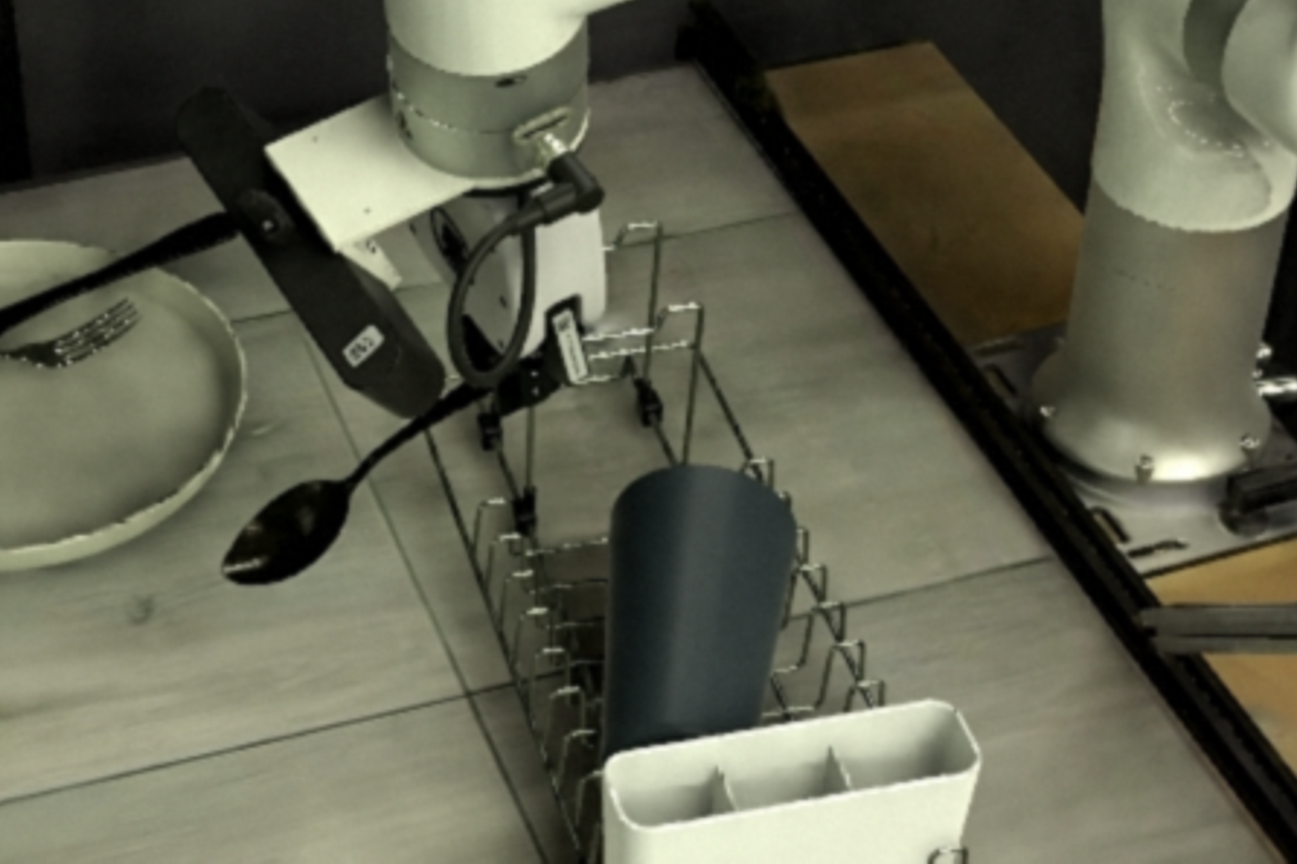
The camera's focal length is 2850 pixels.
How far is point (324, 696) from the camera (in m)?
1.34
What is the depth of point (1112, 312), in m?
1.41
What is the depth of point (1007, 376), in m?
1.52
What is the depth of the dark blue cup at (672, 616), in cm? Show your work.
True span: about 7.9 cm
Opposite edges: (605, 614), (782, 621)
Span in the image = sqrt((782 - 605)^2 + (621 - 614)^2) = 177 px
Depth = focal length * true span / span in the image = 2850 * 7.9 / 177 = 127.2 cm
